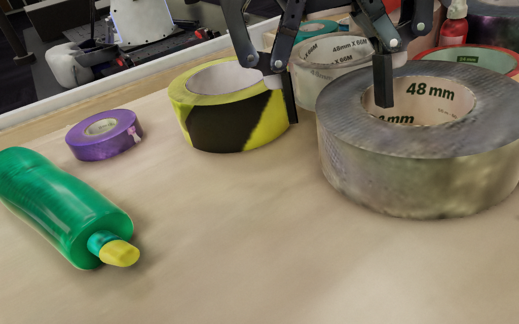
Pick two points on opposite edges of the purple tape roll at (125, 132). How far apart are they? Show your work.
True size ~ 7.0 cm
Edge pixels: (71, 151), (137, 118)
Size in the image = sqrt((137 - 71)**2 + (151 - 118)**2) = 74 px
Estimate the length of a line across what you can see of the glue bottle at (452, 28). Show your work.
True size ~ 2.5 cm
Edge pixels: (452, 19), (453, 44)
Size in the image = sqrt((453 - 452)**2 + (44 - 19)**2) = 25 px
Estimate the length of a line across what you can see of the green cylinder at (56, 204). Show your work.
True size ~ 4.7 cm
Edge pixels: (35, 229), (79, 179)
Size in the image = sqrt((79 - 35)**2 + (229 - 179)**2) = 67 px
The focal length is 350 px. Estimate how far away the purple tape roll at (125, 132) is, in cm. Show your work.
Depth = focal length * true size / size in the image = 350 * 7.0 / 74 = 33.1 cm
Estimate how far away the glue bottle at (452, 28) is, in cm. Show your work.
Depth = focal length * true size / size in the image = 350 * 2.5 / 25 = 35.0 cm
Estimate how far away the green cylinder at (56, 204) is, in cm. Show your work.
Depth = focal length * true size / size in the image = 350 * 4.7 / 67 = 24.6 cm
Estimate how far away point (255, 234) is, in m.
0.23
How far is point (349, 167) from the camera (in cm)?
22.7
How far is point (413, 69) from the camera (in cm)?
28.3
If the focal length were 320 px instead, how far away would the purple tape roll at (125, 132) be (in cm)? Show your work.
Depth = focal length * true size / size in the image = 320 * 7.0 / 74 = 30.3 cm
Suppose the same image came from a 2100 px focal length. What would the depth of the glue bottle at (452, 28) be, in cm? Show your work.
Depth = focal length * true size / size in the image = 2100 * 2.5 / 25 = 210.0 cm
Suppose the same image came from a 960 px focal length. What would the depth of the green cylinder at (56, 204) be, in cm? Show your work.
Depth = focal length * true size / size in the image = 960 * 4.7 / 67 = 67.3 cm
